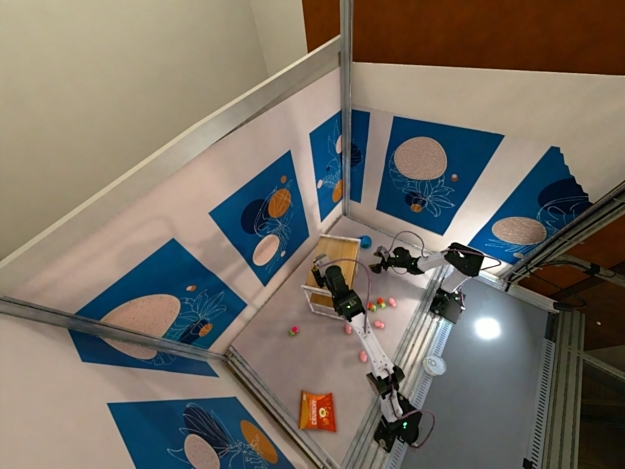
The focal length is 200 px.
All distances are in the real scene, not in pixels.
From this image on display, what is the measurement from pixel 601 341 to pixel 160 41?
333.0cm

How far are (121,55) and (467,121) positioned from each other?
1990 mm

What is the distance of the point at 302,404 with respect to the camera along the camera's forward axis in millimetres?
912

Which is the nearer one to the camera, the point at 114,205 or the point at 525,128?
the point at 114,205

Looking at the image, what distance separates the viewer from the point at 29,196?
122.9 centimetres

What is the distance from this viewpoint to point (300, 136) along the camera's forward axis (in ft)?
2.889

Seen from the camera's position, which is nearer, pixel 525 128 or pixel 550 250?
pixel 525 128

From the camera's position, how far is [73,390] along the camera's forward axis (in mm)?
367

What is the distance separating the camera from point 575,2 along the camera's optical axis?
546 mm

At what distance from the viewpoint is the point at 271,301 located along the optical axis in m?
1.240

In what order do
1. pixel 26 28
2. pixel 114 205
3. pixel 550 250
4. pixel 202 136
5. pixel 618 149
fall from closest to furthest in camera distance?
pixel 114 205, pixel 202 136, pixel 618 149, pixel 550 250, pixel 26 28

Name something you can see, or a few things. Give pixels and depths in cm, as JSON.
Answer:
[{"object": "packet", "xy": [312, 410], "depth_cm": 88.3}, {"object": "silver can", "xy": [435, 362], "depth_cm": 89.4}]

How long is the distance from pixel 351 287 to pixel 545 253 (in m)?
0.862

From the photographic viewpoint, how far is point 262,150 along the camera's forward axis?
0.751 metres

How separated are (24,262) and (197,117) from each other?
1770mm

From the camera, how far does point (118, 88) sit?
4.353ft

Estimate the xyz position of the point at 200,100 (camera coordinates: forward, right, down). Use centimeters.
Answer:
(172.1, -94.5, -113.1)

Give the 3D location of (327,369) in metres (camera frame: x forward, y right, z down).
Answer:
(0.993, 0.075, 0.660)
